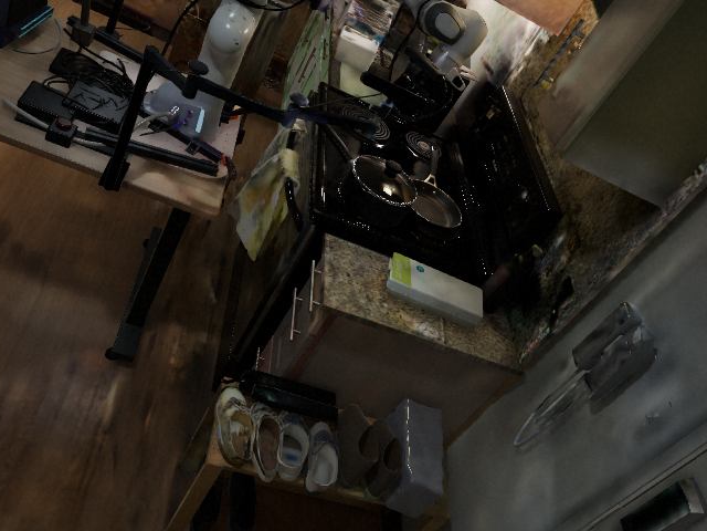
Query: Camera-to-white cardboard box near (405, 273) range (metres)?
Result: around 1.78 m
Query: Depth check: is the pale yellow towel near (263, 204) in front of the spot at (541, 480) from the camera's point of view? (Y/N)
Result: N
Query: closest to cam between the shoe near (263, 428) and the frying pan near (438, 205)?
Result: the shoe
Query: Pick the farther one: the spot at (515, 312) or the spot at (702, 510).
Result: the spot at (515, 312)
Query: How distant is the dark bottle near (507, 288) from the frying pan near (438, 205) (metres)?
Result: around 0.38 m
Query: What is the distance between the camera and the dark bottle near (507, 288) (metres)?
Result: around 1.87 m
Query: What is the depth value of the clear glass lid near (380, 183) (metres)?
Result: around 1.82 m
